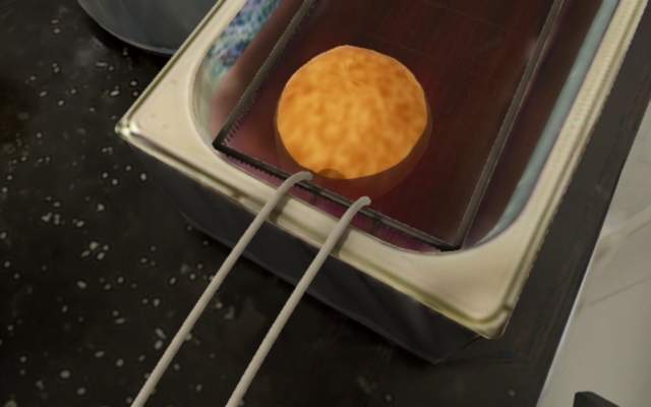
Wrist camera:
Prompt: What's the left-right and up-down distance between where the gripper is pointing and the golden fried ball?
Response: 17 mm right, 27 mm up

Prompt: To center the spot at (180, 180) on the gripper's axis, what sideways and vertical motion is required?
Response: 70 mm left, 2 mm up

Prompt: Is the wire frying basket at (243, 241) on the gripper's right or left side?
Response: left

